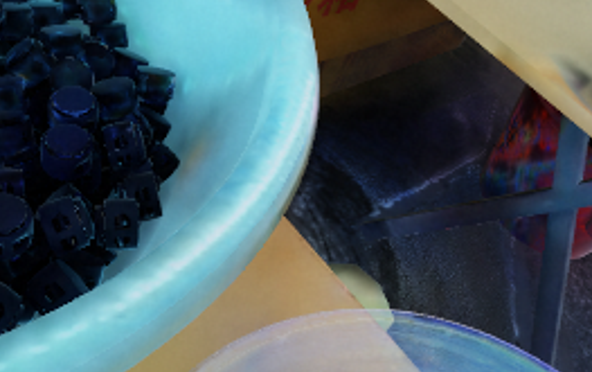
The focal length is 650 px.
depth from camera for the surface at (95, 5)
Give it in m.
Around 0.279 metres.
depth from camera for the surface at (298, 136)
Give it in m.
Around 0.182 metres.
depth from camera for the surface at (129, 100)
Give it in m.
Around 0.239 metres.
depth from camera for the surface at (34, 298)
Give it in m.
Around 0.177 metres.
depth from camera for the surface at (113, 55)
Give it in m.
Around 0.270 metres.
